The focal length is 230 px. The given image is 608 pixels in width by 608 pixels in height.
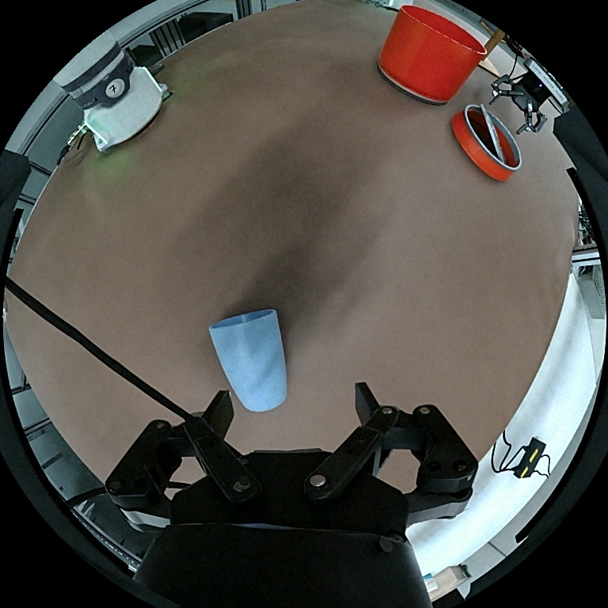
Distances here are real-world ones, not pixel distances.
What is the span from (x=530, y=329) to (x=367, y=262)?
0.405 m

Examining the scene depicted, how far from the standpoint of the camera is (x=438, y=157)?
0.306m

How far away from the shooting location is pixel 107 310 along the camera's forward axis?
0.934 ft

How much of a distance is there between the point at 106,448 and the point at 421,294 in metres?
0.649

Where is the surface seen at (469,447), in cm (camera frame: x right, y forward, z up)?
(32.9, 31.6, -28.5)

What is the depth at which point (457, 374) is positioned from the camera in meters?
0.311

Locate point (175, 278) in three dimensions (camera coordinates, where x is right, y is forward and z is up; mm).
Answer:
(-180, 290, 36)

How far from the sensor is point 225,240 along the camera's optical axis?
0.293 m

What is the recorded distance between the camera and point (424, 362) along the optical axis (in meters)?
0.308

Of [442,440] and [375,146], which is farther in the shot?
[375,146]

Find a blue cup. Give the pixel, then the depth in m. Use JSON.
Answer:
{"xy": [265, 369], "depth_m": 0.230}

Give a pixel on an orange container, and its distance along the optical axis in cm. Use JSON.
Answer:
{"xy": [416, 68], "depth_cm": 22.6}

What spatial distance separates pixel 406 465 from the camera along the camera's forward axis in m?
0.310

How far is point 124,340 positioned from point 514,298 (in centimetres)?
68.7

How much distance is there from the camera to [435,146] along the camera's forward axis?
30.6cm

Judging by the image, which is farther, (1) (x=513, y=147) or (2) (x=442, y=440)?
(1) (x=513, y=147)

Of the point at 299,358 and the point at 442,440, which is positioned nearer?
the point at 442,440

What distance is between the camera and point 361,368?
30.3 centimetres

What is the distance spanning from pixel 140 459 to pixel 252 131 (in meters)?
0.407
